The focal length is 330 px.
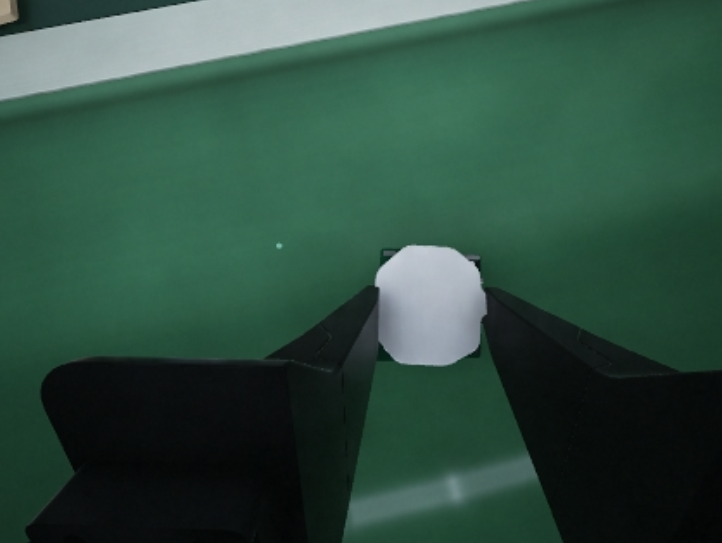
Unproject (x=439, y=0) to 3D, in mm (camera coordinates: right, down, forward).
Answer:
(45, -154, 177)

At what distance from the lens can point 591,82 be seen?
16.6 centimetres

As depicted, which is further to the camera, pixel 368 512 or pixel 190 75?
pixel 190 75

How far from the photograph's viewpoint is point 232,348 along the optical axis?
15.8 cm

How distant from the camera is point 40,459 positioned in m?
0.156

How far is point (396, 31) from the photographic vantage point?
17.8cm

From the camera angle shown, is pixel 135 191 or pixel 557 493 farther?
pixel 135 191

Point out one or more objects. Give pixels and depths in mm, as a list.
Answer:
- circuit board [448,315]: 103 mm

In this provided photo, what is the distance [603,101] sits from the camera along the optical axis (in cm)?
16.4

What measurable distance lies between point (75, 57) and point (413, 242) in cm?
20.9

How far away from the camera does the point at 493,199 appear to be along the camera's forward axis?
160 millimetres

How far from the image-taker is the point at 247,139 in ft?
0.568

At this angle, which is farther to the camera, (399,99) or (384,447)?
(399,99)

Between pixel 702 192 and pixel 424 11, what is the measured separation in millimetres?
175

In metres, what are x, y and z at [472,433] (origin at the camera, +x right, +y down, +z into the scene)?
(0.049, 0.070, 0.146)

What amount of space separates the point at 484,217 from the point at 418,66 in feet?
0.300

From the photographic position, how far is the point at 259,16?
0.597ft

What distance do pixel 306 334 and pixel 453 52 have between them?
180 mm
